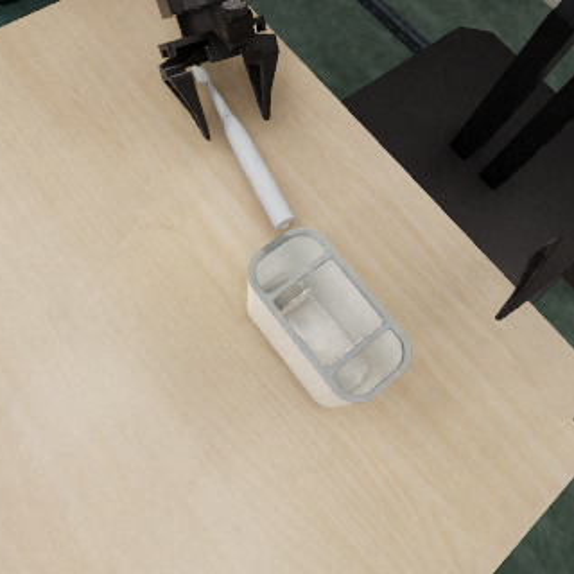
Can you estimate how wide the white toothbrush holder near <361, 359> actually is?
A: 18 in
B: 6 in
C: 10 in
B
